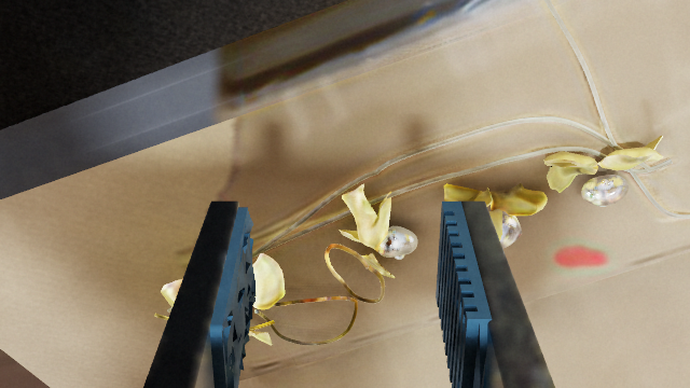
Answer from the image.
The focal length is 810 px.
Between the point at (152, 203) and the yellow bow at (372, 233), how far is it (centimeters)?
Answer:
Approximately 9.1 cm
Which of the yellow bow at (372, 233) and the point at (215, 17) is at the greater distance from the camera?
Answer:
The yellow bow at (372, 233)
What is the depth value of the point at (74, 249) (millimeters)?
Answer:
Approximately 352 mm
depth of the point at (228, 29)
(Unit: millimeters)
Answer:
Approximately 281 mm
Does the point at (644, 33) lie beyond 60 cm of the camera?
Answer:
No
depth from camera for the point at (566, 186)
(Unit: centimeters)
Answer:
Approximately 34.0 cm
